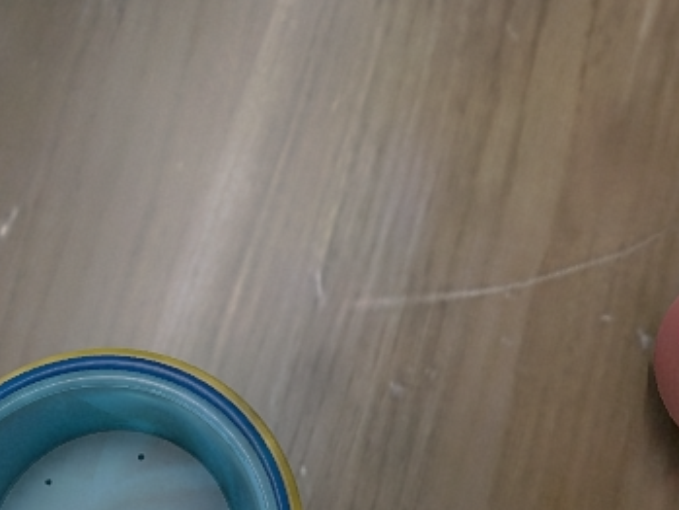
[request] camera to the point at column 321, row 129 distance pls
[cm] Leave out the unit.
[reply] 33.7
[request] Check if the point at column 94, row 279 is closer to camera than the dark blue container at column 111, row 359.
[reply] No.
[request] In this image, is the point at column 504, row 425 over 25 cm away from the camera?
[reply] Yes.
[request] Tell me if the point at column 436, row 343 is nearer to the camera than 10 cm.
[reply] No.
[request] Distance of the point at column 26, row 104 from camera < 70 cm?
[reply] Yes.
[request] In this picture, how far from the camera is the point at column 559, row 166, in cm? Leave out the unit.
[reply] 34.1
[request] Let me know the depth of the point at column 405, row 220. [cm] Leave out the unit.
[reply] 33.3
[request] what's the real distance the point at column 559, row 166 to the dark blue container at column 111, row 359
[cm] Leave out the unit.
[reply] 14.8
